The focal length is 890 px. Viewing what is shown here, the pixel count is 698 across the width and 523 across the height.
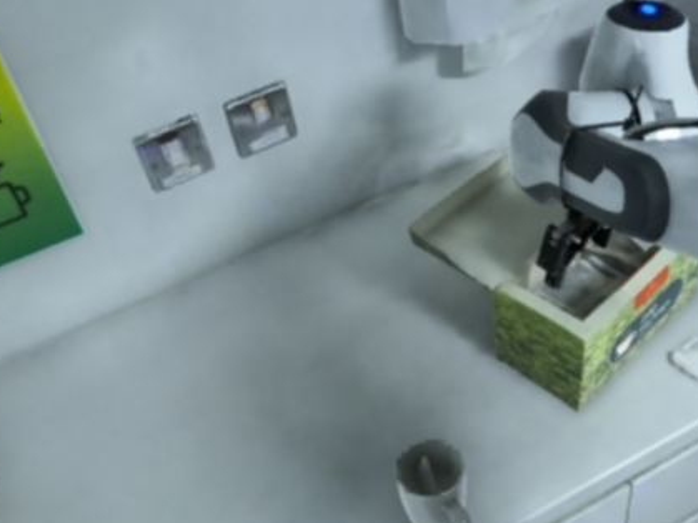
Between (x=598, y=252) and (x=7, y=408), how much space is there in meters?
0.787

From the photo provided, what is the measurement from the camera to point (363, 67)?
47.77 inches

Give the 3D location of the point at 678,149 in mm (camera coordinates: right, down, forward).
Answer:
(220, -75, 583)

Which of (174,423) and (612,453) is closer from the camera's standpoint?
(612,453)

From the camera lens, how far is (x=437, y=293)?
1196 millimetres

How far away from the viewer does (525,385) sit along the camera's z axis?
105.9 centimetres

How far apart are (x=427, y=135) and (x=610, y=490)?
589 mm

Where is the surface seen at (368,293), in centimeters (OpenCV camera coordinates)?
(2.8, 4.5, 121.5)

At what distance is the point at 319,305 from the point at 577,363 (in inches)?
15.20

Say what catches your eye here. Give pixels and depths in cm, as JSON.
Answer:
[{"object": "mug", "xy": [448, 463], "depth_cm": 91.3}]

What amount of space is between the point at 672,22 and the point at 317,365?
23.47 inches

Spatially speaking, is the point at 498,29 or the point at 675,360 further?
the point at 498,29

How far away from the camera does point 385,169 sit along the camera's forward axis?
1.333 meters

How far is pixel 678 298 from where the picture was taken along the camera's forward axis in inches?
42.52

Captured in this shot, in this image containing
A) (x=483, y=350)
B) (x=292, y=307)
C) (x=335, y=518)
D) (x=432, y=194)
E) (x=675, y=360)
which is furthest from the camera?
(x=432, y=194)

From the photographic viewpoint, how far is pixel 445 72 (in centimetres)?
127.9

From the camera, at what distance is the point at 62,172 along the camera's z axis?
1.109m

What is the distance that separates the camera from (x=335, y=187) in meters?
1.311
